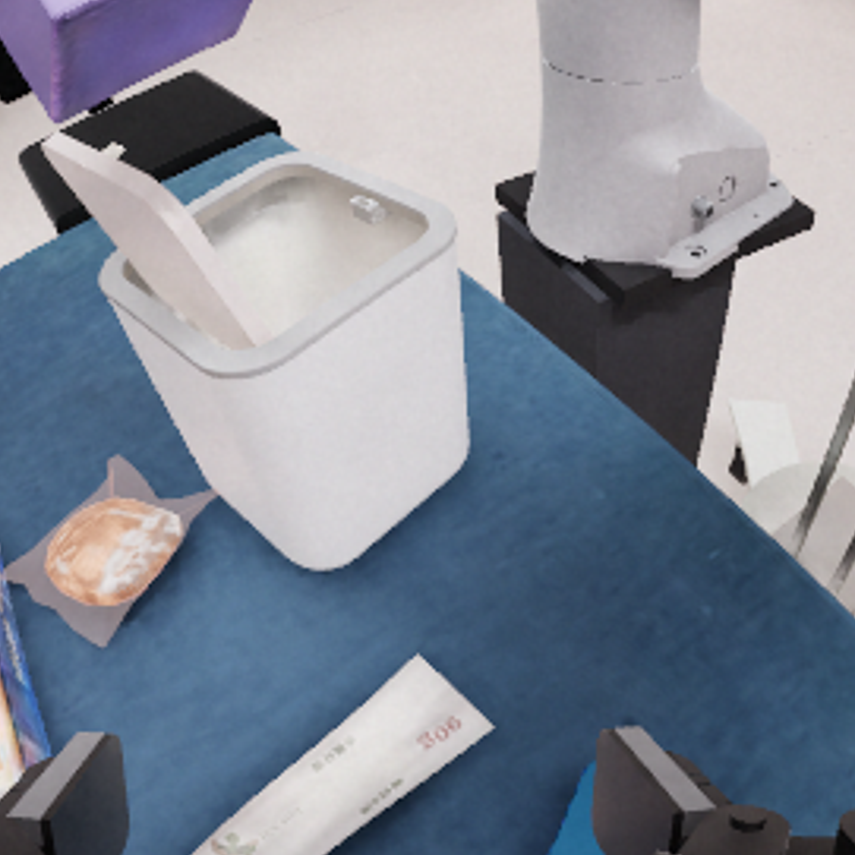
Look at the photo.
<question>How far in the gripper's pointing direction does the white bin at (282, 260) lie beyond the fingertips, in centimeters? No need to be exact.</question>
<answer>34 cm.</answer>
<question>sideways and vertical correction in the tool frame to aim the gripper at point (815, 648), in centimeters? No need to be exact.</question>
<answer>23 cm to the right, then 5 cm down.</answer>
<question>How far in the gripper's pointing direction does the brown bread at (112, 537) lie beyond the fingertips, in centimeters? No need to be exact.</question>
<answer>32 cm.</answer>
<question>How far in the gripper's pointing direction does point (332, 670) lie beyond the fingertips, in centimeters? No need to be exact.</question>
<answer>27 cm.</answer>
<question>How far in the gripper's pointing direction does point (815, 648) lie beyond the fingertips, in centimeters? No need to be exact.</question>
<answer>22 cm.</answer>
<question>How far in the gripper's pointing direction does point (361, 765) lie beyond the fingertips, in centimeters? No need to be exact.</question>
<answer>22 cm.</answer>
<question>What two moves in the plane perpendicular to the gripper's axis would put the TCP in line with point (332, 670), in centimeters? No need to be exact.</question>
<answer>1 cm to the left, then 6 cm down.</answer>
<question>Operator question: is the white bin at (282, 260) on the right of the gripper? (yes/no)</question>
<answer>No.</answer>
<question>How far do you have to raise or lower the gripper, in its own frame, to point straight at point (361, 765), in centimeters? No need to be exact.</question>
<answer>9 cm down.</answer>
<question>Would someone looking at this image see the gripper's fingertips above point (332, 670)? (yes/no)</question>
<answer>No.</answer>
